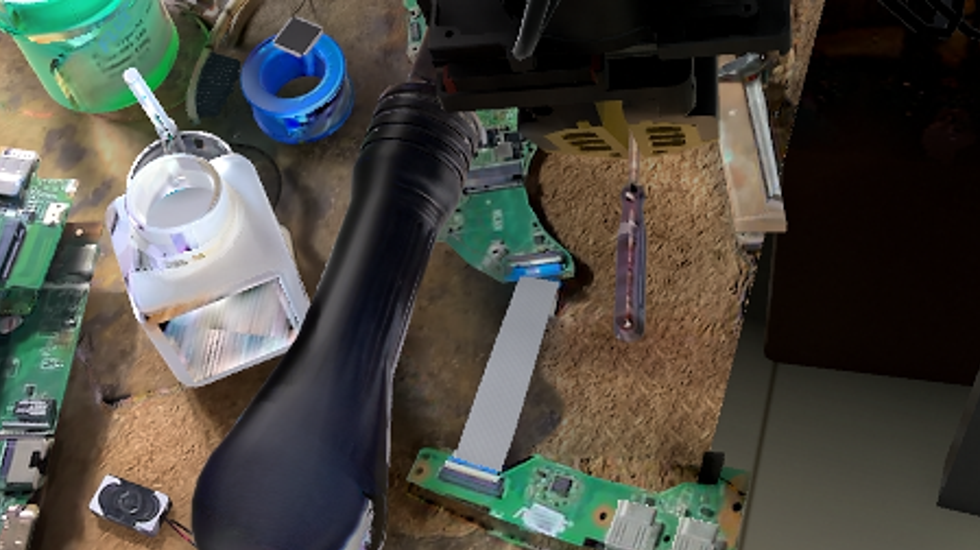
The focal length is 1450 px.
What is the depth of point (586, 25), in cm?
37.9
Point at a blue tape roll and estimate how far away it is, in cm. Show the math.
Position in the image: (258, 86)
Endpoints: (242, 89), (353, 89)
Apparent size = 353 - 242 = 111 px
Real size ≈ 4.2 cm
Depth = focal length · real size / apparent size = 1450 · 4.2 / 111 = 54.9 cm
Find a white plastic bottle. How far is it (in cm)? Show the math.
Position in the image: (228, 300)
Endpoints: (128, 292), (281, 231)
Apparent size = √((281 - 128)² + (292 - 231)²) = 165 px
Real size ≈ 5.2 cm
Depth = focal length · real size / apparent size = 1450 · 5.2 / 165 = 45.7 cm
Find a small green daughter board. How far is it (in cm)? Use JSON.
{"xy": [577, 505], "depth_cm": 45.2}
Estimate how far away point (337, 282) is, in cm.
47.0
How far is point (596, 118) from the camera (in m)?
0.418
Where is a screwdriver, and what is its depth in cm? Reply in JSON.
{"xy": [634, 330], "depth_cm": 43.5}
